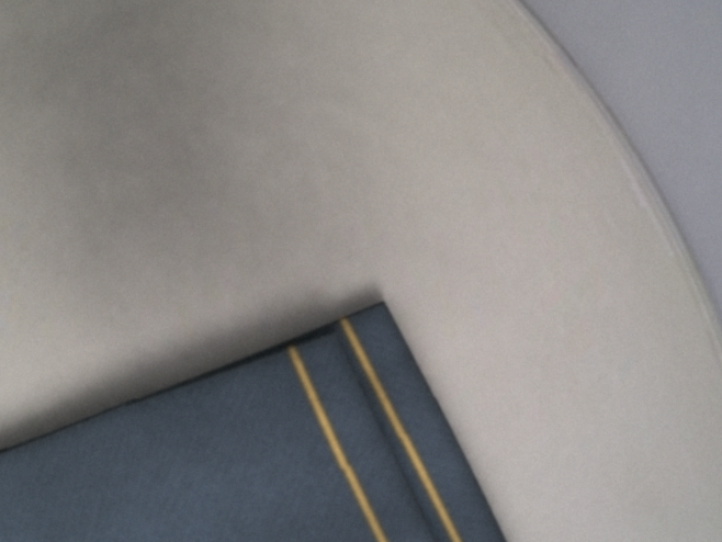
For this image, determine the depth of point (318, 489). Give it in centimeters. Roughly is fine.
14 centimetres

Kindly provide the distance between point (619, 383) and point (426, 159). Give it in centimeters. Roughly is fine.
12 centimetres

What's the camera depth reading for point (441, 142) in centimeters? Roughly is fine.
19 centimetres

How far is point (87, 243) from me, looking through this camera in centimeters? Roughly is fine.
16 centimetres

